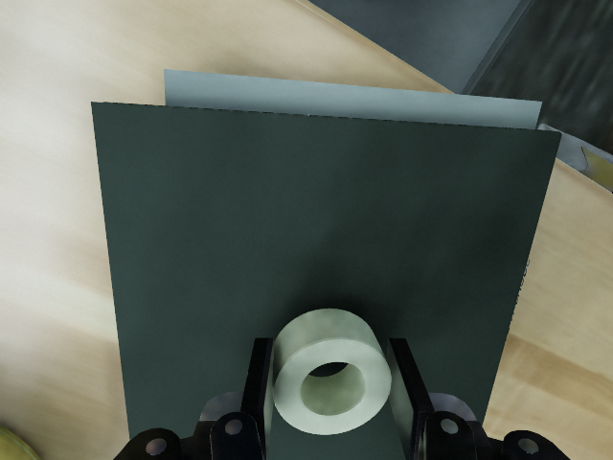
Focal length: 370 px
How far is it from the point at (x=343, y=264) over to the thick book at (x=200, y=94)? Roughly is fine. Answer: Close to 8 cm.
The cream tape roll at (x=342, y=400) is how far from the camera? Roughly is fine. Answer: Maybe 14 cm.
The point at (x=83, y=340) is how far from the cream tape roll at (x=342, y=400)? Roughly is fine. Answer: roughly 15 cm
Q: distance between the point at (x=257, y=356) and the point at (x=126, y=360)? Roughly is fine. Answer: About 7 cm.
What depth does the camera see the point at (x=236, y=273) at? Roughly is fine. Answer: It's roughly 15 cm from the lens.
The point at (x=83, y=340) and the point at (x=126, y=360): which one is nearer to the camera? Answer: the point at (x=126, y=360)
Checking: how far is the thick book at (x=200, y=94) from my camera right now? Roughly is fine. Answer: I'd estimate 14 cm.
